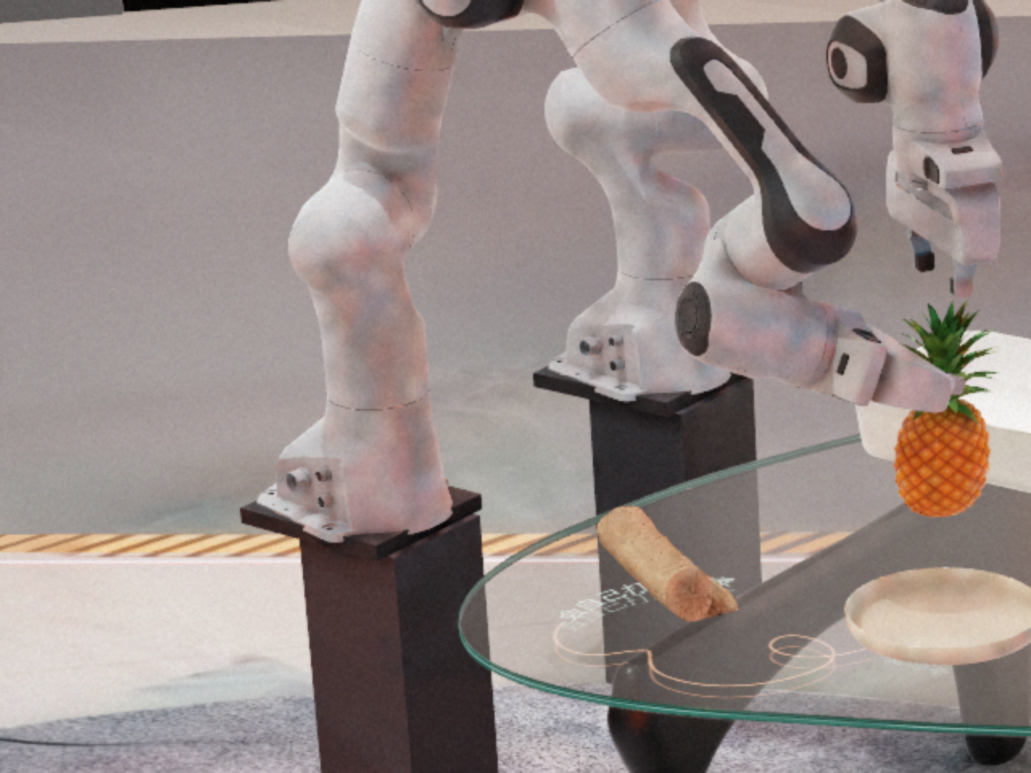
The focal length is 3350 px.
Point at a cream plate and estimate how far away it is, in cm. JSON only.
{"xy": [975, 620], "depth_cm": 328.9}
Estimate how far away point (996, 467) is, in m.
3.609
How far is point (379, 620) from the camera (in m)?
3.595
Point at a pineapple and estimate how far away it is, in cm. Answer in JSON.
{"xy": [951, 475], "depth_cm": 334.9}
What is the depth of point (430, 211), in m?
3.561
